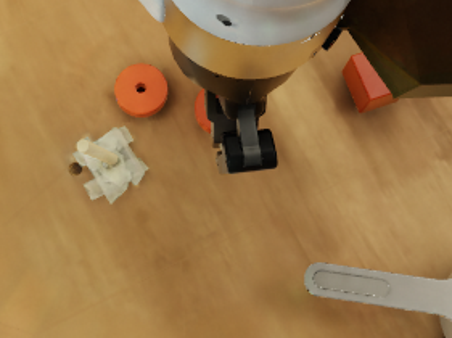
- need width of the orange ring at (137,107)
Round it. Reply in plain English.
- Measured across, the orange ring at (137,107) comes to 4 cm.
